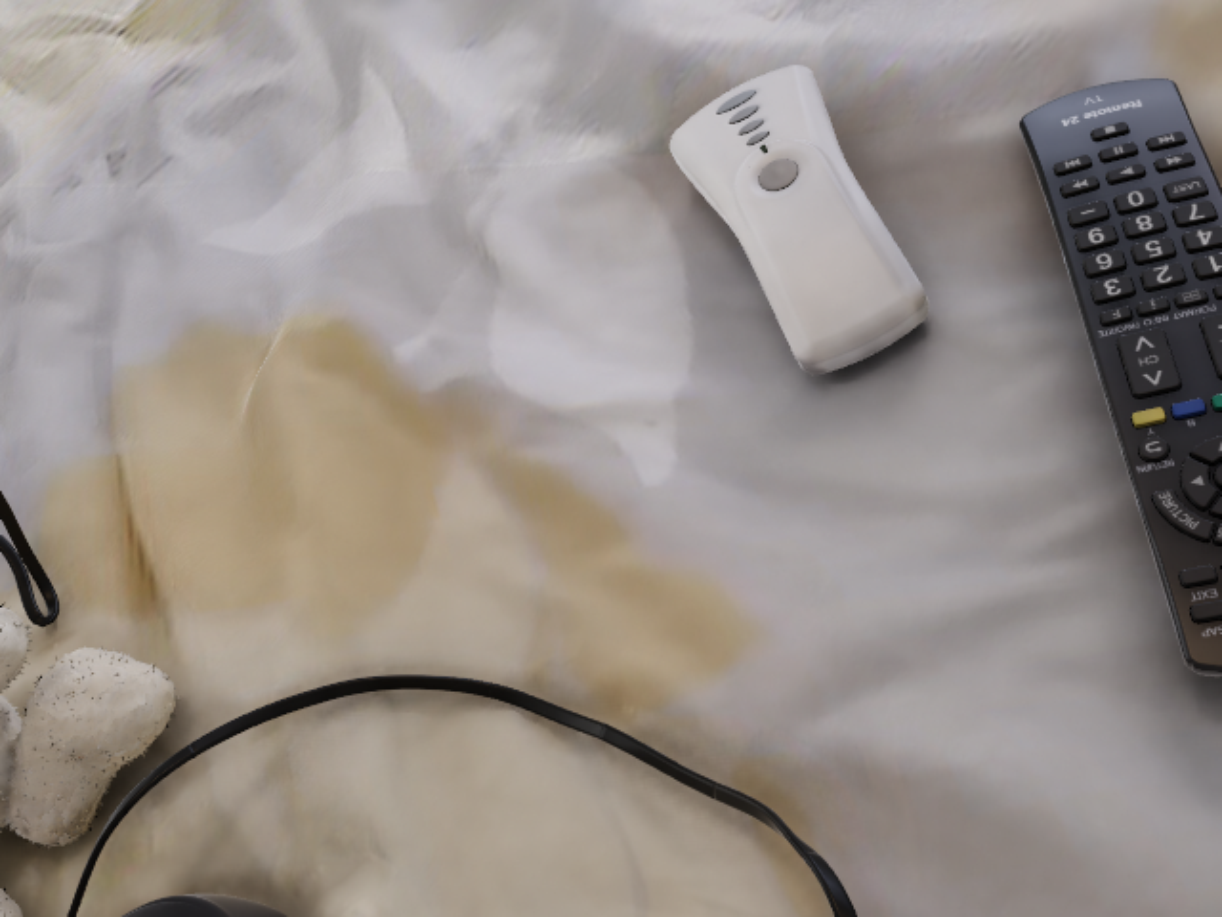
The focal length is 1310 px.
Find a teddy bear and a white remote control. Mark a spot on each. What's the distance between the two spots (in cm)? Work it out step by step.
Teddy bear: pixel (81, 749), depth ≈ 43.8 cm
White remote control: pixel (804, 262), depth ≈ 44.3 cm
Difference across the image ≈ 29.2 cm
Depth difference = 44.3 − 43.8 = 0.5 cm
Total distance = √(difference across the image² + depth difference²) = √(29.2² + 0.5²) = 29.2 cm
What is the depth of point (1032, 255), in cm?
44.6
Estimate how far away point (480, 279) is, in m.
0.545
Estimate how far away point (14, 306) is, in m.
0.639
